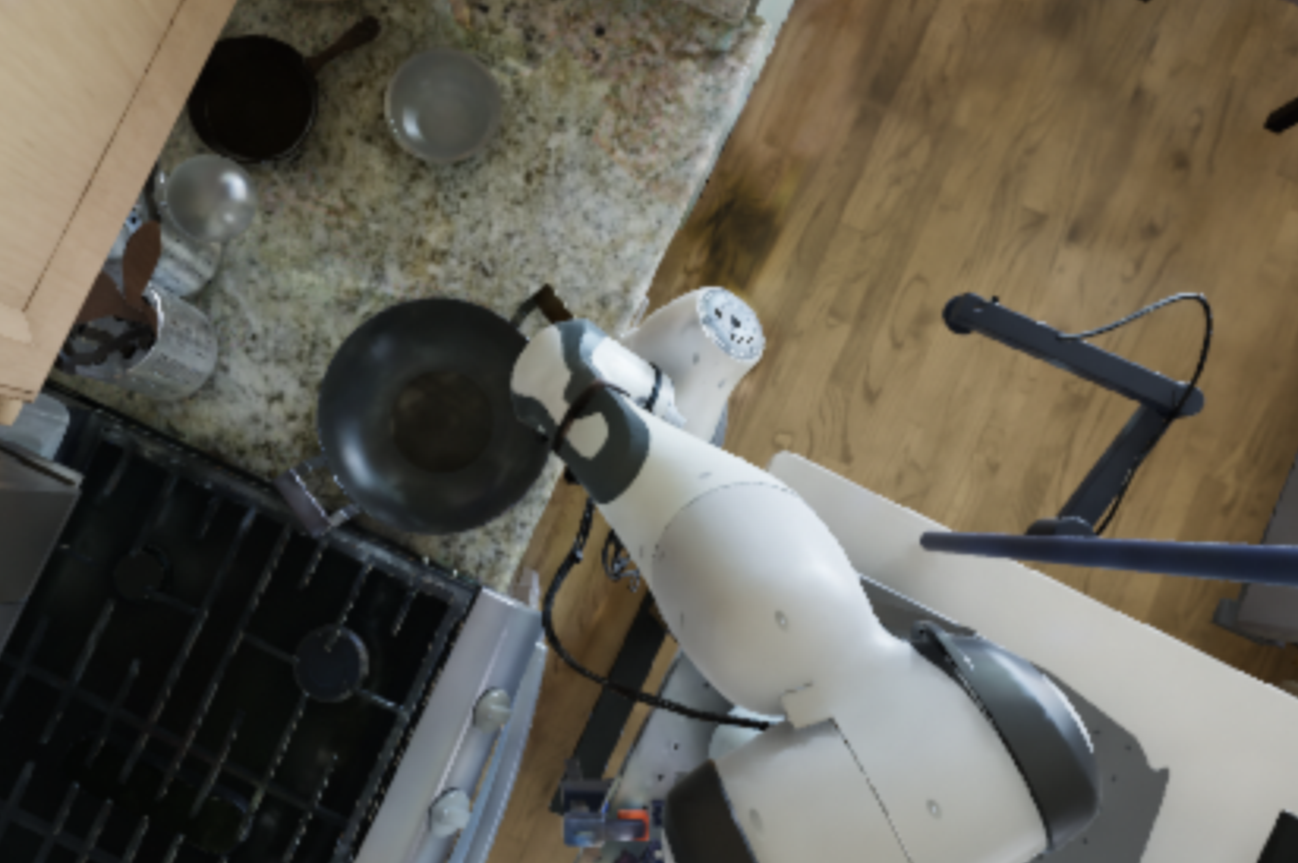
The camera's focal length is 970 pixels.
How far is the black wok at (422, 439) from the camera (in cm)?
110.2
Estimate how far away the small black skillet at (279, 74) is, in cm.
113.9
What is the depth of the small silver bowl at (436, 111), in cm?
113.7
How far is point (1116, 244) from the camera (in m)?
2.09
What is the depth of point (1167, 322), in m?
2.07
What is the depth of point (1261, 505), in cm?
204.2
